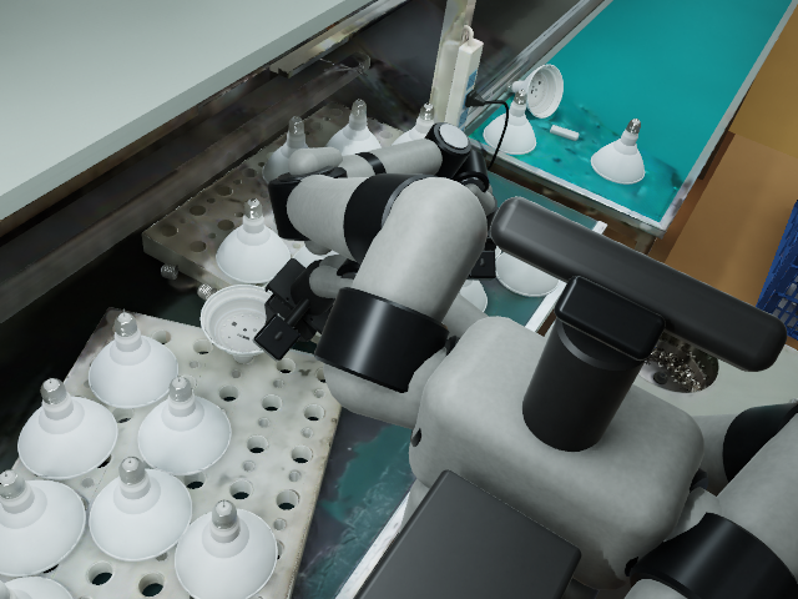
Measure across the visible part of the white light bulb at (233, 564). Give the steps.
Actual size ≈ 11.4 cm
Edge pixels: (192, 523), (260, 591)
Size in pixels = sqrt((260 - 192)^2 + (591 - 523)^2) = 96 px
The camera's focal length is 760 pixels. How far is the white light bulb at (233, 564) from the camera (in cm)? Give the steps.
Distance = focal length * actual size / size in pixels = 760 * 11.4 / 96 = 90.2 cm
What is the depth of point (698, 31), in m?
2.210
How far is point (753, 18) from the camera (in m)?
2.327
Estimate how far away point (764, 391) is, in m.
1.338
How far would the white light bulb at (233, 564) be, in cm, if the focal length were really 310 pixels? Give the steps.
Distance = focal length * actual size / size in pixels = 310 * 11.4 / 96 = 36.8 cm
